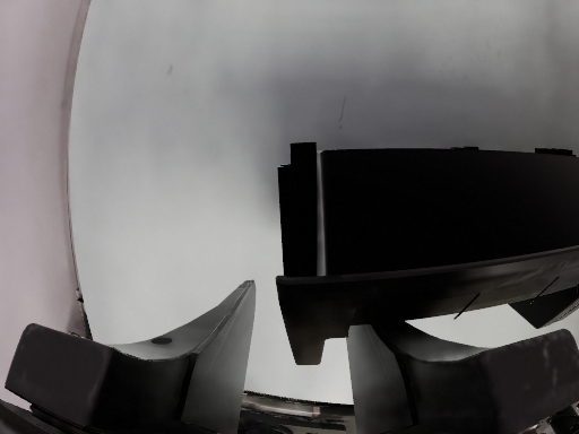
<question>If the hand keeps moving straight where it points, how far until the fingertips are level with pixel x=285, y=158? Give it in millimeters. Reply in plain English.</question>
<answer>The gripper's remaining advance to be level with pixel x=285, y=158 is 107 mm.</answer>
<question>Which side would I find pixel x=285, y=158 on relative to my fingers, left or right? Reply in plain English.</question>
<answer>Relative to my fingers, pixel x=285, y=158 is on my left.</answer>
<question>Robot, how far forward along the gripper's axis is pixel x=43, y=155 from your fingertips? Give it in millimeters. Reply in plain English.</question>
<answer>Along where the gripper points, the separation between its tips and pixel x=43, y=155 is 126 mm.</answer>
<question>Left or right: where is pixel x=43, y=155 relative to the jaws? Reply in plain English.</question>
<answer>To line up with pixel x=43, y=155, the gripper must shift left.</answer>
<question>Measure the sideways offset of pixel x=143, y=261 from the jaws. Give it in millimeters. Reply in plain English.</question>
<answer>The sideways correction needed to align the end effector with pixel x=143, y=261 is 148 mm to the left.</answer>
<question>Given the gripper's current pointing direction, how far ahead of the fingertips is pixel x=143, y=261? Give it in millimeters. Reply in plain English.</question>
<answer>For the fingertips to be even with pixel x=143, y=261, the arm must advance 68 mm.</answer>
